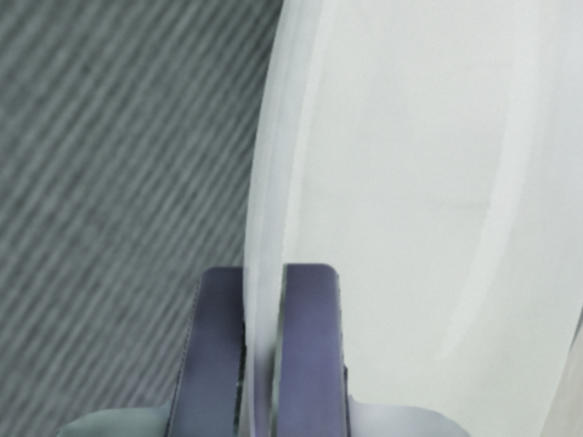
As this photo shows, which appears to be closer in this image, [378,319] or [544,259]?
[378,319]

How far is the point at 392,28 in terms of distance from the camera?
0.439 ft

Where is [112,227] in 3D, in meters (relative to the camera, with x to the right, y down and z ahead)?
(-0.027, 0.001, 0.122)

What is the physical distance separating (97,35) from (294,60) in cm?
4.0

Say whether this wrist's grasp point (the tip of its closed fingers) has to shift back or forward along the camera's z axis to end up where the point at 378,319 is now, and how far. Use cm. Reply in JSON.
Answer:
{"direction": "forward", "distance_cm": 4.1}

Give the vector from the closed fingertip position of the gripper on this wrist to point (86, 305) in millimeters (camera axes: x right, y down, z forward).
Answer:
(-27, -3, 11)

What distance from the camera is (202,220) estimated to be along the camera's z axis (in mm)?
138

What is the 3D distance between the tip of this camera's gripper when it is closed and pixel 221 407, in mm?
33

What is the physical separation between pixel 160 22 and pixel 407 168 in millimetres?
53

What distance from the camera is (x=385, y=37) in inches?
5.21

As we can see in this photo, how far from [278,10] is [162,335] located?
2.29 inches

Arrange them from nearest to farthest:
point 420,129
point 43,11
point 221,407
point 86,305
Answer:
point 221,407 → point 43,11 → point 86,305 → point 420,129

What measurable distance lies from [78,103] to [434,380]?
0.114 m

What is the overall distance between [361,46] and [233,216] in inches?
1.50

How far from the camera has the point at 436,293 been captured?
6.90 inches

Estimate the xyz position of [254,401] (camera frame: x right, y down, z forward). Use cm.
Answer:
(-0.4, 2.0, 8.9)

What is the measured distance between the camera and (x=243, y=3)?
0.429 feet

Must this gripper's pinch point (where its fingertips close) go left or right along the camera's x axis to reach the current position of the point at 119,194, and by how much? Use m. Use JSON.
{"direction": "left", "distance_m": 0.022}

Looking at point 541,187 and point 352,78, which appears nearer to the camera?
point 352,78

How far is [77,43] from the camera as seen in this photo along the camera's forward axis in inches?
4.23

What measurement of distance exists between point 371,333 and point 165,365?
38mm

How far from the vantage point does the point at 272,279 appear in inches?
3.35

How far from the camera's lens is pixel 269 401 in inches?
3.53

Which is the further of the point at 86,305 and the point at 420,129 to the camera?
the point at 420,129

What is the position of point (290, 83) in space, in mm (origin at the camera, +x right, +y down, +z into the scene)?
(0, -13, 82)

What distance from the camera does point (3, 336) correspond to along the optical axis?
11.1cm

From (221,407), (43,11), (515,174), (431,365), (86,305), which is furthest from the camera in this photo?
(515,174)
